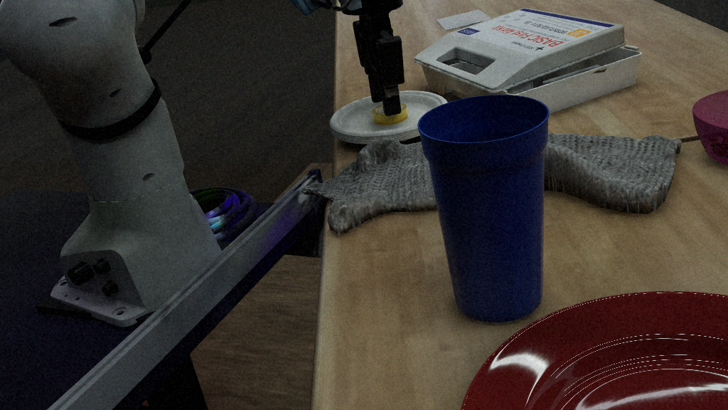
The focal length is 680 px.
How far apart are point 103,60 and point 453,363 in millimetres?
414

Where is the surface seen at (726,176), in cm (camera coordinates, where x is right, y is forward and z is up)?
(34.0, 63.4, 2.7)

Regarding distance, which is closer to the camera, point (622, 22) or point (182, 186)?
point (182, 186)

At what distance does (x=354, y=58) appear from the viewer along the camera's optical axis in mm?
1229

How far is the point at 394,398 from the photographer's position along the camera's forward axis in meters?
0.45

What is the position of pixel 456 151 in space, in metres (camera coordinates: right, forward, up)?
(0.059, 0.430, 0.034)

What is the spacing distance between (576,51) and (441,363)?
1.705ft

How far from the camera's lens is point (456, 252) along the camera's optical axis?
48.1 cm

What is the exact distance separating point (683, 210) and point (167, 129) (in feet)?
1.74

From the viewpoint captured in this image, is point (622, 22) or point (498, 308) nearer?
point (498, 308)

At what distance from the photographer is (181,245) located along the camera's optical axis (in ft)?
2.55

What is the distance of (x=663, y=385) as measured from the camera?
0.41 metres

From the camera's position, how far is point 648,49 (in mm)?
1003

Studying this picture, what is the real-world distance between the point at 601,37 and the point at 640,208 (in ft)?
1.09

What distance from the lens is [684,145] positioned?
705 millimetres

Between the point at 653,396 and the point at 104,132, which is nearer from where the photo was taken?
the point at 653,396

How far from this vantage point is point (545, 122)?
1.435ft
